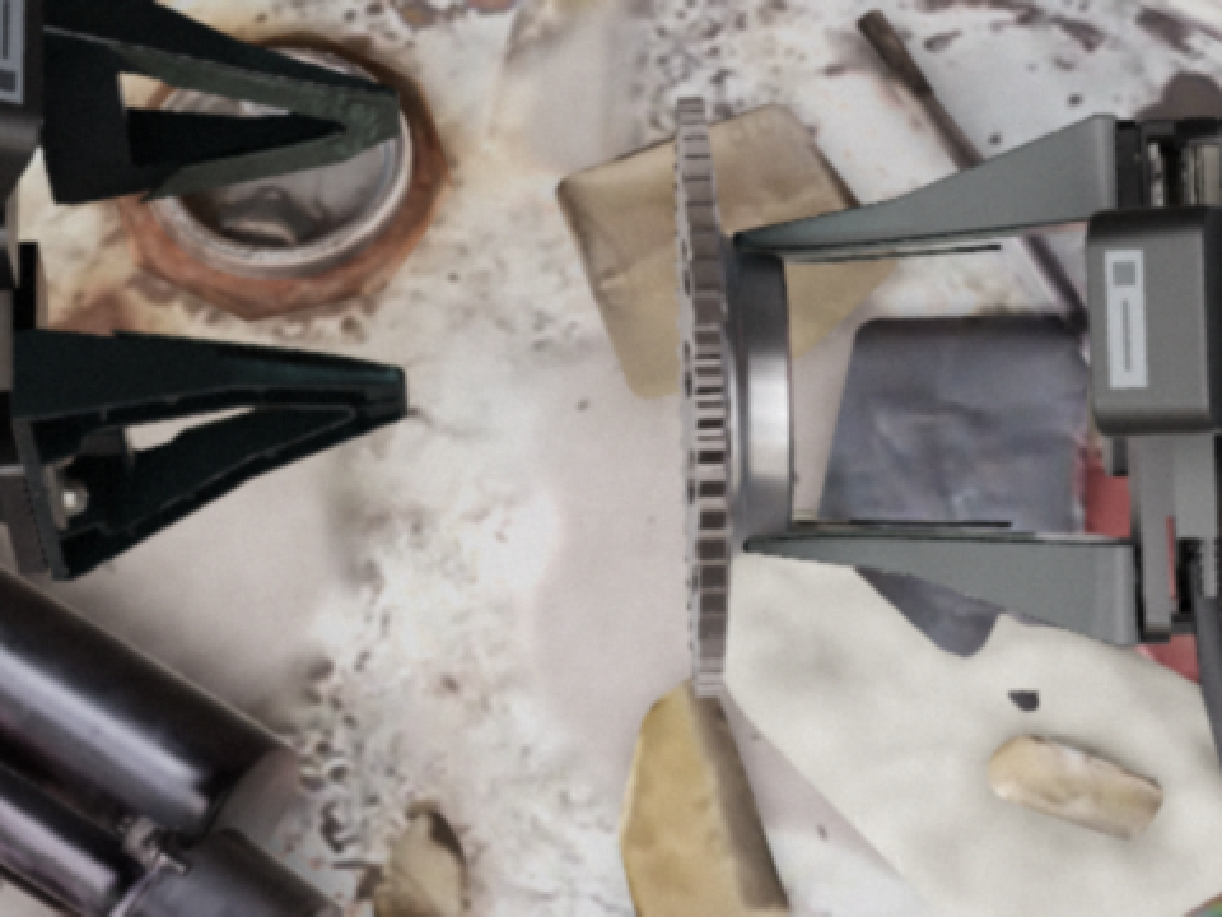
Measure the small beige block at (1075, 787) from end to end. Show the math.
Actual size ≈ 4.0 cm
Edge pixels: (992, 756), (1152, 817)
Size in the image = sqrt((1152 - 992)^2 + (817 - 756)^2) = 171 px
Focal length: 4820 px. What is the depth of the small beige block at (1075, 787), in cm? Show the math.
Distance = focal length * actual size / size in the image = 4820 * 4.0 / 171 = 112.7 cm
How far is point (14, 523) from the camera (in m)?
0.963
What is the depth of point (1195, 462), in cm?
88.8
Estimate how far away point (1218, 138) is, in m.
0.941
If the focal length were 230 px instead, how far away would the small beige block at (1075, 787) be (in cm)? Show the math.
Distance = focal length * actual size / size in the image = 230 * 4.0 / 171 = 5.4 cm
